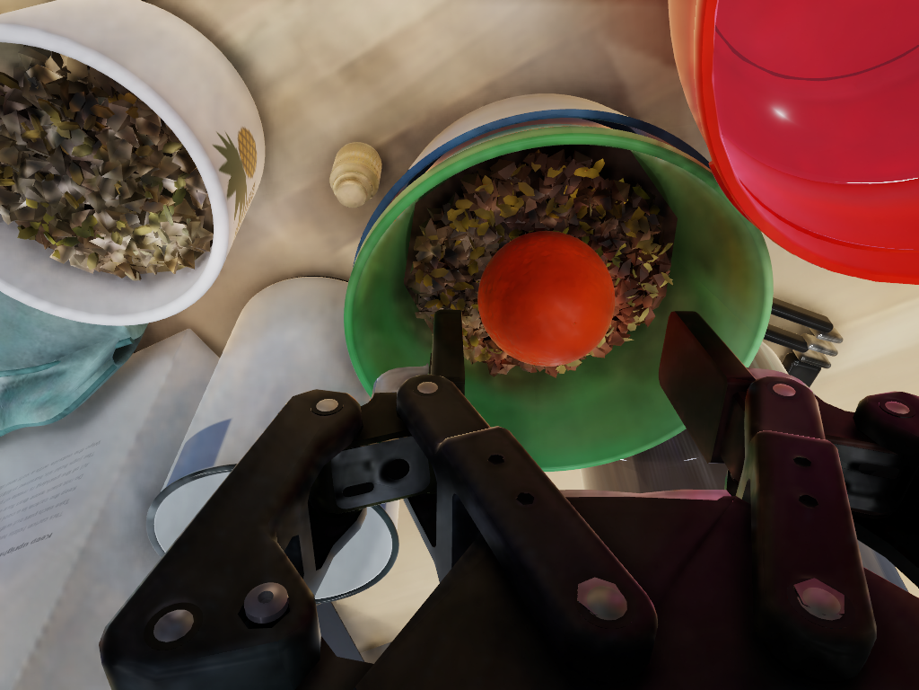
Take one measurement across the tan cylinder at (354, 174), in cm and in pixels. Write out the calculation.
True size ~ 1.5 cm
Edges: (332, 169), (379, 181)
Size in pixels = sqrt((379 - 332)**2 + (181 - 169)**2) = 49 px
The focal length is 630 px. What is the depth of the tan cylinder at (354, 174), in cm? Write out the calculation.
Depth = focal length * true size / size in pixels = 630 * 1.5 / 49 = 19.3 cm
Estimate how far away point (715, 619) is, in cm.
7.6
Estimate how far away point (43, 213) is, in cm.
17.5
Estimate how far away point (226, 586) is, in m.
0.077
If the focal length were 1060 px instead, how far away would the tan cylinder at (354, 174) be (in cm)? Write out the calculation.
Depth = focal length * true size / size in pixels = 1060 * 1.5 / 49 = 32.4 cm
